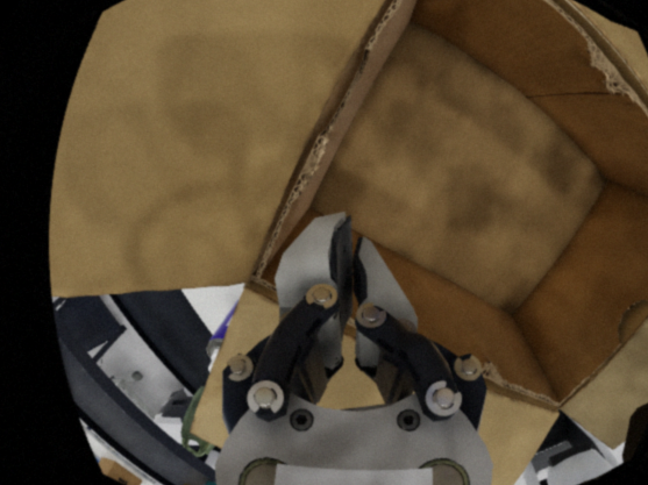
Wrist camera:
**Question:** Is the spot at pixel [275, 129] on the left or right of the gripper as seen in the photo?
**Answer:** Left for the spot at pixel [275, 129].

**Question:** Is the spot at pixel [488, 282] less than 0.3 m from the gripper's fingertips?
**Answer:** yes

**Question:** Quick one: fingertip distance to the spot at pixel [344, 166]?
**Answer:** Around 0.168 m to the spot at pixel [344, 166].

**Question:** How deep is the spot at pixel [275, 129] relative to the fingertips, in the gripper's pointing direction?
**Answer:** 0.019 m forward.

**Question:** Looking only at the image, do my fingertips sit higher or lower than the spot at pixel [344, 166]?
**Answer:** In the image, the fingertips appear lower than the spot at pixel [344, 166].

